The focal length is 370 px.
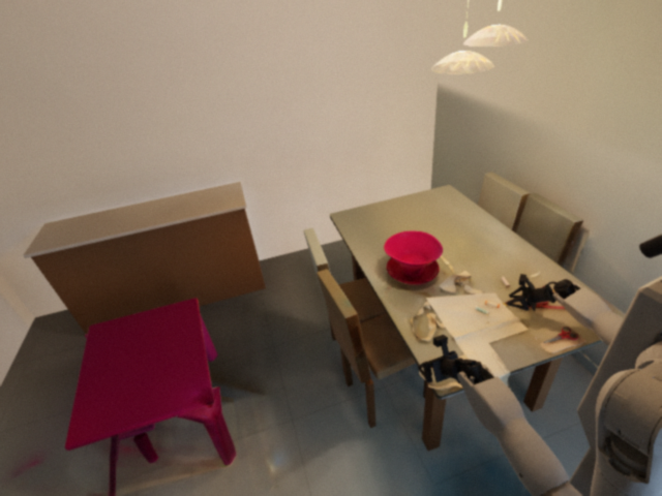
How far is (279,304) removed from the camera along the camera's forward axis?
295.0 cm

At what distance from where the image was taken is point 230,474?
1942 mm

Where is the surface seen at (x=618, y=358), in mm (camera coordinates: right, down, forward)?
(602, 231, 781)

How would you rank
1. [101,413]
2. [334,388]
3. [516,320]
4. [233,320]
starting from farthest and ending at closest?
[233,320] > [334,388] > [101,413] > [516,320]

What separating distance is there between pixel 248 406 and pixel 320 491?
2.143 ft

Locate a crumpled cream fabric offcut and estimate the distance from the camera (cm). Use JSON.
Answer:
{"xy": [451, 287], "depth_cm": 173.7}

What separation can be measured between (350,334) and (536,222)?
4.367 feet

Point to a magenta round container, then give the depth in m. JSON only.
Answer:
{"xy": [407, 259], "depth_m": 1.864}

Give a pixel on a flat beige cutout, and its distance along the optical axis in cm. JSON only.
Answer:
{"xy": [562, 343], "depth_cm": 144.0}

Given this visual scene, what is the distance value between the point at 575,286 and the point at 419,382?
116.3 cm

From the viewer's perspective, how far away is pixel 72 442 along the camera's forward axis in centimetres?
163.0

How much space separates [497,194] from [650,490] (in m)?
1.955

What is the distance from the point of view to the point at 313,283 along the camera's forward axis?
10.208ft

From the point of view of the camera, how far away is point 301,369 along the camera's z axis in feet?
7.972

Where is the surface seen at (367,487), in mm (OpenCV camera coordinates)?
(181, 1178, 1830)

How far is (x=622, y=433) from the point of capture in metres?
0.620

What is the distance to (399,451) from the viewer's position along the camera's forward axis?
6.410ft

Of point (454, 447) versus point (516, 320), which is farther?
point (454, 447)

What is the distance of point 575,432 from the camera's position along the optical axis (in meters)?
1.941

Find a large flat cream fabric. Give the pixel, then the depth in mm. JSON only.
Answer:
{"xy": [491, 327], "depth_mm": 1541}

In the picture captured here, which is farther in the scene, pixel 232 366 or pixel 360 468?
pixel 232 366
